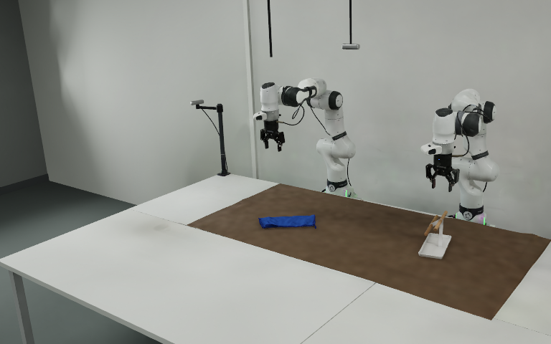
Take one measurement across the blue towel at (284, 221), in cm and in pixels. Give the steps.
Physical span ~ 29.1 cm
Edges: (259, 221), (315, 221)
Span in pixels = 315 - 259 = 56 px
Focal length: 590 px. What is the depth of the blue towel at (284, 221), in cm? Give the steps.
Depth = focal length * physical span / span in pixels = 590 * 29.1 / 56 = 306.6 cm
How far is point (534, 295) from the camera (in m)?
2.256
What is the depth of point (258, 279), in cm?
247.4
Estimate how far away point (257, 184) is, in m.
3.691
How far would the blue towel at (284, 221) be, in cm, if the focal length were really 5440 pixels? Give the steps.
Depth = focal length * physical span / span in pixels = 5440 * 29.1 / 56 = 2826.9 cm
